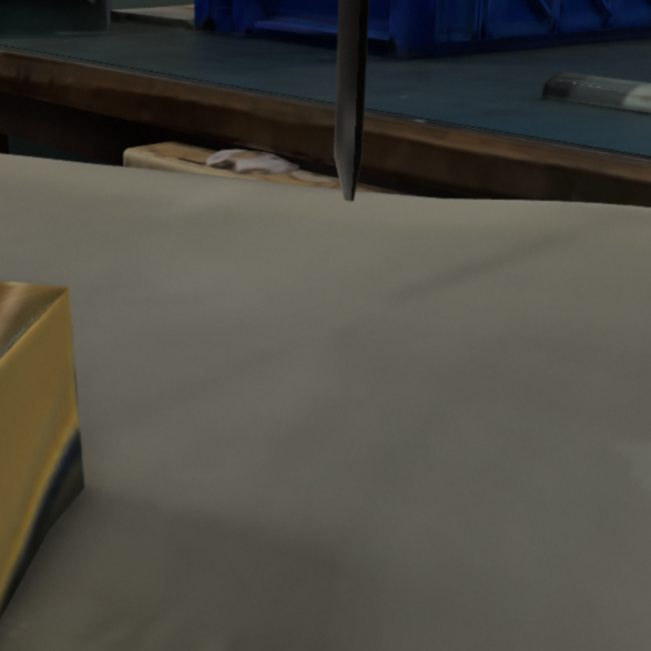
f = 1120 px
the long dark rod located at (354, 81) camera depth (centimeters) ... 17.0
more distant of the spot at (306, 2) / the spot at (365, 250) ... spot at (306, 2)
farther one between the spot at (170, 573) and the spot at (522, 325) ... spot at (522, 325)
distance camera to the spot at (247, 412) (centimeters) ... 14.8
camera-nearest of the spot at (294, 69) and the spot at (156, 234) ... spot at (156, 234)
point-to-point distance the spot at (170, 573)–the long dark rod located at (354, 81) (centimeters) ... 8.7
